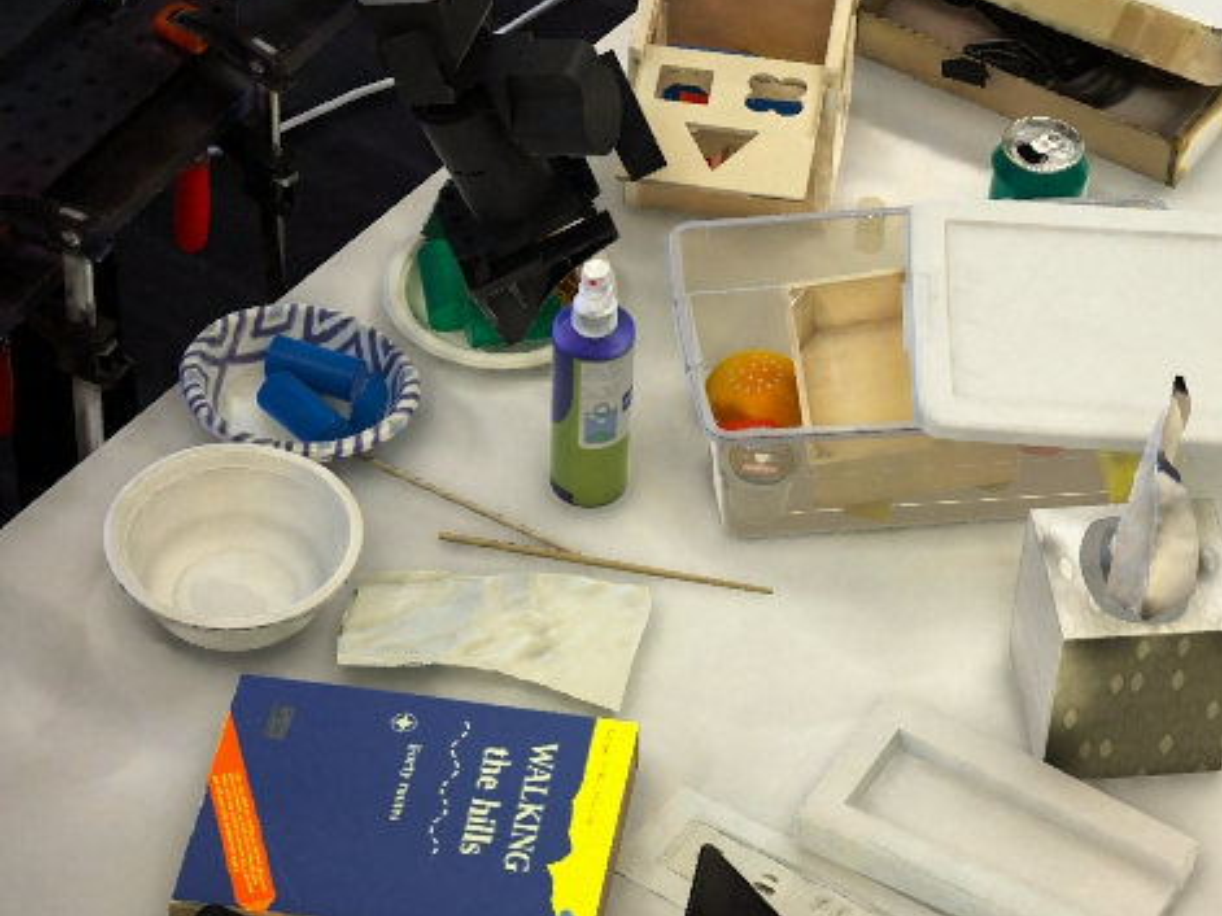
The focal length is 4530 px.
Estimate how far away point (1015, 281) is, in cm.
286.7
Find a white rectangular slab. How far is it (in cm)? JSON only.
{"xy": [906, 777], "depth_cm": 272.2}
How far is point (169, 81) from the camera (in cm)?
289.2
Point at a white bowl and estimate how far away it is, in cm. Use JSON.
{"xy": [229, 585], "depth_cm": 279.1}
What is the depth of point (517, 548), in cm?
283.4
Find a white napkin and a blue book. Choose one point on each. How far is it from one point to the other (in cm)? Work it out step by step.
White napkin: at (543, 631), depth ≈ 277.0 cm
Blue book: at (533, 829), depth ≈ 262.1 cm
Offset in the image plane ≈ 11.0 cm
Depth offset = 277.0 - 262.1 = 14.9 cm
Distance = sqrt(offset in the image plane^2 + depth offset^2) = sqrt(11.0^2 + 14.9^2) = 18.5 cm
